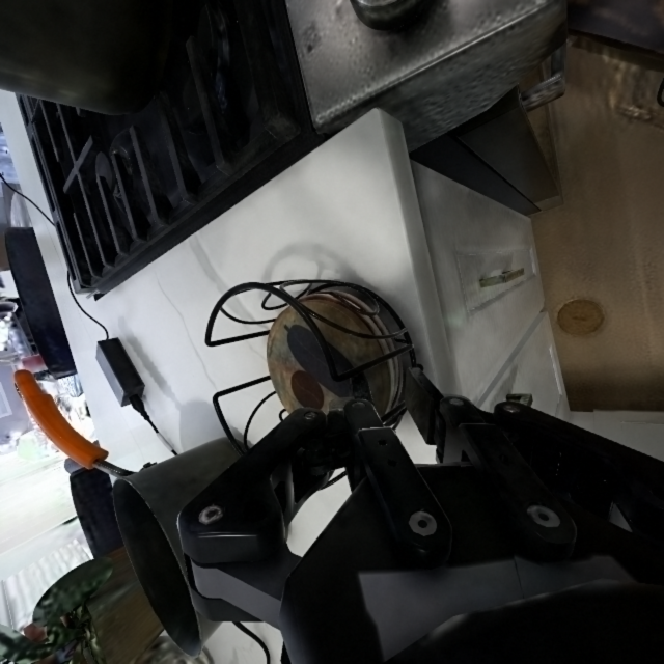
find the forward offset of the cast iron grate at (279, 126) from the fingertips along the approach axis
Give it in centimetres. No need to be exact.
8 cm.
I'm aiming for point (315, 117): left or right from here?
Left.
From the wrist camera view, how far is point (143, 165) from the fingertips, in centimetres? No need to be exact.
32 cm.
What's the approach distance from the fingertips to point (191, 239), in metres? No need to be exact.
0.21 m.
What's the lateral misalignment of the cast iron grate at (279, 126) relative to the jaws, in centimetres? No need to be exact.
Left by 6 cm.
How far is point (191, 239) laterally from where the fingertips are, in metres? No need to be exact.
Left by 0.17 m.
